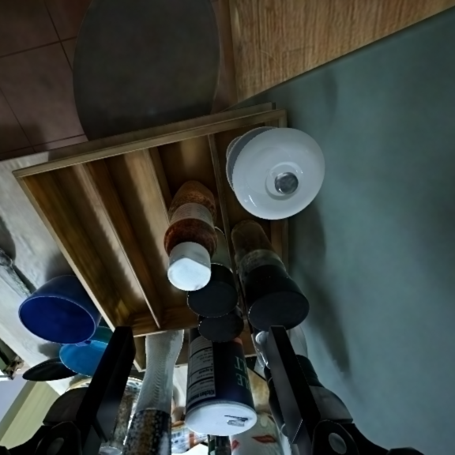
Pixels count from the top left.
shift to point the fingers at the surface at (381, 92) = Right 0.088 meters, then up 0.116 meters
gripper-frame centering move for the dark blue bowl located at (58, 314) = Left 0.247 meters, then down 0.184 meters
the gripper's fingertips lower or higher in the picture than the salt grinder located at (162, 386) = Higher
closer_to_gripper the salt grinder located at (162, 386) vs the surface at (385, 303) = The surface at (385, 303)
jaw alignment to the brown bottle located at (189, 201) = Left 0.011 meters, then up 0.039 meters
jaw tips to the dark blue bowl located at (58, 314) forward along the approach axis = 0.168 meters
